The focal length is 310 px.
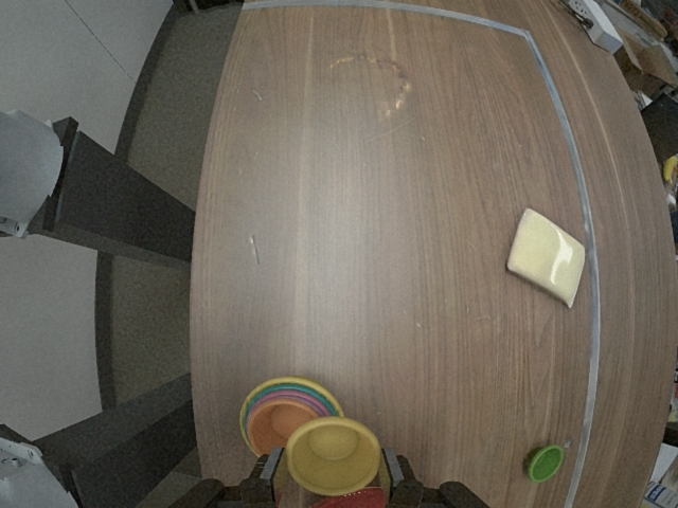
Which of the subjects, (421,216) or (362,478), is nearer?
(362,478)

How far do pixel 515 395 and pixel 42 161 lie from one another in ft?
2.097

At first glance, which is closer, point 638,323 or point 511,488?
point 511,488

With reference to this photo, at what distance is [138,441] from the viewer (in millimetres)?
412

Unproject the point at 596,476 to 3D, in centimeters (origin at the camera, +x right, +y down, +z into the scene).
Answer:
(37.8, 32.7, 24.5)

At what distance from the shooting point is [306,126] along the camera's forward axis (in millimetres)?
307

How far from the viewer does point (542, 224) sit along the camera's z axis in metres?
0.279

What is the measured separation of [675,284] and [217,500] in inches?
25.87

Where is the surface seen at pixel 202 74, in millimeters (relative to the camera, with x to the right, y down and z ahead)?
(-726, -957, 1323)

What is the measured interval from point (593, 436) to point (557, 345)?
0.171 metres

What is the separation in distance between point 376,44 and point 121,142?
1403 mm

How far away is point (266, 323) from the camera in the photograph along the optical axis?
27.6 cm

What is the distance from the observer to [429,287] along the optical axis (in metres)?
0.284

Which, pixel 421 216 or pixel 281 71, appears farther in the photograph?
pixel 281 71

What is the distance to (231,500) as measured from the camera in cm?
9.6

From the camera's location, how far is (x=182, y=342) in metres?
1.124

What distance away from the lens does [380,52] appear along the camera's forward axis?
32.7 cm
